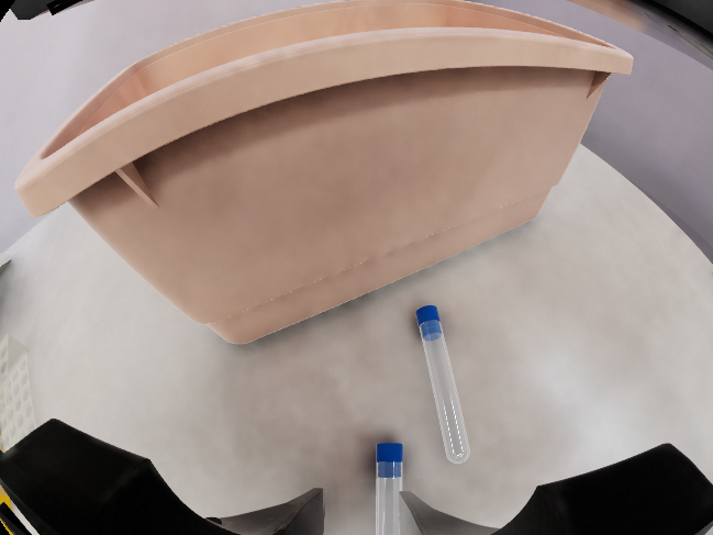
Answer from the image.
Taking 6 cm as the threshold, is the pink plastic bin at x=465, y=102 beyond it from the camera?
[A] Yes [B] No
[A]
Camera-to-clear test tube at x=450, y=402 range?
[A] 13.3 cm [B] 3.9 cm [C] 7.2 cm [D] 2.1 cm
[A]
Depth to the spot at x=383, y=276, please.
[A] 10.0 cm [B] 17.5 cm
[B]
the depth at the spot at x=561, y=29?
[A] 12.8 cm [B] 6.3 cm
[A]
